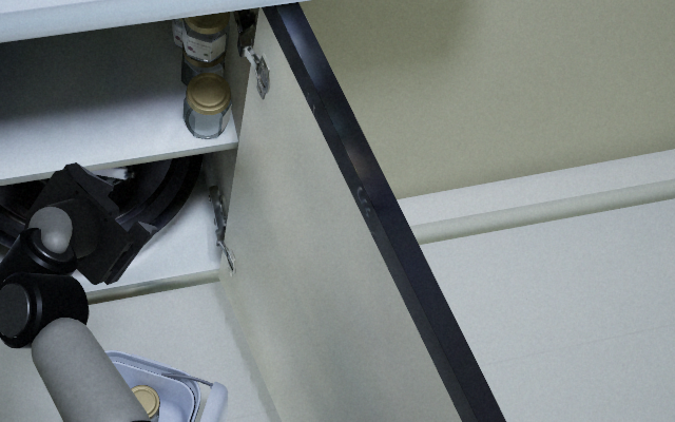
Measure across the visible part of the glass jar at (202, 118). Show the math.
Actual span: about 5.0 cm
Opposite edges: (183, 118), (229, 119)
Span in pixels = sqrt((229 - 183)^2 + (119 - 118)^2) = 46 px
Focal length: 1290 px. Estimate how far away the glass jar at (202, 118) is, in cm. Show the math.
Distance = focal length * actual span / span in pixels = 1290 * 5.0 / 46 = 140.2 cm
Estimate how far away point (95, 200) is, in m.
1.240
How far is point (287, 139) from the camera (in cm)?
119.2
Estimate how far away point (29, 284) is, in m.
1.075
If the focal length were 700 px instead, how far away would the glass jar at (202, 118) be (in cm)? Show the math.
Distance = focal length * actual span / span in pixels = 700 * 5.0 / 46 = 76.1 cm
